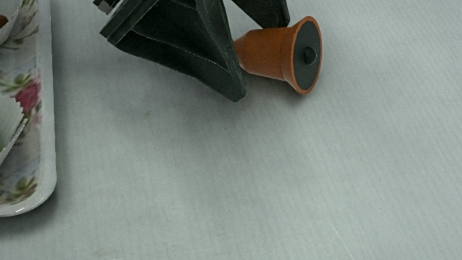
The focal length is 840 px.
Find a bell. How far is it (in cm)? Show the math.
Location: (302, 41)
Edge pixels: (245, 70), (321, 51)
Size in the image = sqrt((321 - 245)^2 + (70 - 51)^2) = 78 px
Physical size: about 4.8 cm
Distance = focal length * physical size / size in the image = 840 * 4.8 / 78 = 51.7 cm
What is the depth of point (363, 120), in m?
0.483
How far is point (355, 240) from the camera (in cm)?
41.1
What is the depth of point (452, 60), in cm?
53.7
